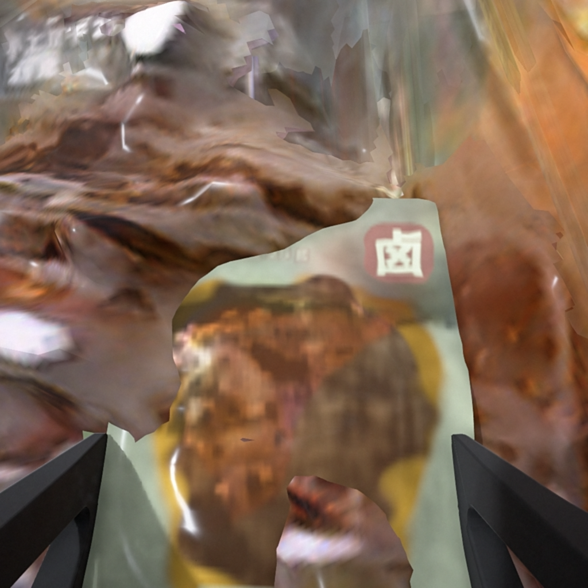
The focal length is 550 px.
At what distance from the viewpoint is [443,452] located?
11.3cm

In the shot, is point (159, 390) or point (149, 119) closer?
point (159, 390)

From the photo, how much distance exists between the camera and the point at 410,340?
0.394 feet

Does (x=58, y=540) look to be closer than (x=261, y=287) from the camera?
Yes

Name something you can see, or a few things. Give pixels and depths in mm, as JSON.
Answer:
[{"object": "snack packet", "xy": [326, 375], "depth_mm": 115}]

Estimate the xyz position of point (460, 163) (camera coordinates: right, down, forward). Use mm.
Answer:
(39, -30, 128)

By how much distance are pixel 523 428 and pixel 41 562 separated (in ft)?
0.32

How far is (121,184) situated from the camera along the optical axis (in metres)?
0.12

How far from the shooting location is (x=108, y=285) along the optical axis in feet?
0.36

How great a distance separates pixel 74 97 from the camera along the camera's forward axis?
14.1cm

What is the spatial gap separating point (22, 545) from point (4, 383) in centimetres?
3.7

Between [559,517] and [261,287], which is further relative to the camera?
[261,287]

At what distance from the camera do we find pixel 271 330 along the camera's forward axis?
0.12 metres

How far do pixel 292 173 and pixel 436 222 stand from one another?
3.9 centimetres

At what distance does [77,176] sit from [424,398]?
0.09 metres

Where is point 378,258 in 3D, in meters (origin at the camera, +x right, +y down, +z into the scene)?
(0.020, -0.009, 0.132)

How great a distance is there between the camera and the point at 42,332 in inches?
3.89

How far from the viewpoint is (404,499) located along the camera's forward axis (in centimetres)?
10.5
